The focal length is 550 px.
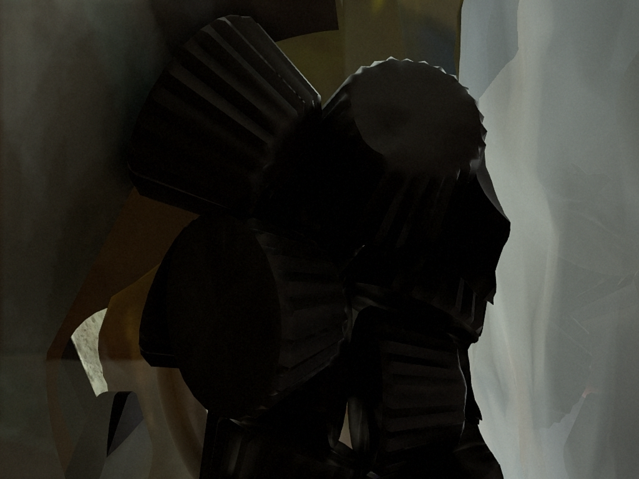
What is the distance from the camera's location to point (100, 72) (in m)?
0.070

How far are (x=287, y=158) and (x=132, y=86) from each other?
0.024 metres

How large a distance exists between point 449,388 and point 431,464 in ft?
0.056

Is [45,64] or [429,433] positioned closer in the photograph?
[45,64]

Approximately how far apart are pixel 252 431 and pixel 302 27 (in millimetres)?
70

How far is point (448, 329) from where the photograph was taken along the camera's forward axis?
10.6 centimetres

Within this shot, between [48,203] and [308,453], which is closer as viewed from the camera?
[48,203]

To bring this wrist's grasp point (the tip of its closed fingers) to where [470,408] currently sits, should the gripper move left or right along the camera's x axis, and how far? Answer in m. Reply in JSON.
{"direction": "right", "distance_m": 0.021}

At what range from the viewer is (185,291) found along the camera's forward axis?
0.290 feet

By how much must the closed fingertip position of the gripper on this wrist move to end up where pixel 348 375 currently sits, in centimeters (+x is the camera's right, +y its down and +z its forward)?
(-0.1, 0.1, 0.3)

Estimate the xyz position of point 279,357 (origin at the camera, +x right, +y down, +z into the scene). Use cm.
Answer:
(-0.5, 1.5, 7.1)

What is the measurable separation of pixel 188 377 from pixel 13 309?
0.029 m

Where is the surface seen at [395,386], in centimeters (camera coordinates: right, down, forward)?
(1.3, 2.4, 9.0)

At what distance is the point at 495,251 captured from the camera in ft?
0.272

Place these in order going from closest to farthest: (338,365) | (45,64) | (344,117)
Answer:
(45,64) < (344,117) < (338,365)

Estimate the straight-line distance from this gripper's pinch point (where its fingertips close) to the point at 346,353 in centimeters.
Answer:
0.5

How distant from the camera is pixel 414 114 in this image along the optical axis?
0.273 ft

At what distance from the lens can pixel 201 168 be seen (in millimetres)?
74

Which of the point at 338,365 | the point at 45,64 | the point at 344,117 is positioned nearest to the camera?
the point at 45,64

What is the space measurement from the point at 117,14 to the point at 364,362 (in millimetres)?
73

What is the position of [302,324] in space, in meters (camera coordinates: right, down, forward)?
(-0.002, 0.011, 0.074)

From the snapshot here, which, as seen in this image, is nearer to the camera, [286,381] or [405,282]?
[286,381]

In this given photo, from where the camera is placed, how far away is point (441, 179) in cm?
8.0

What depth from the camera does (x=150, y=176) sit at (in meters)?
0.076

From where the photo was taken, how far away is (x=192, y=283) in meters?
0.086

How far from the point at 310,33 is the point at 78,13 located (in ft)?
0.138
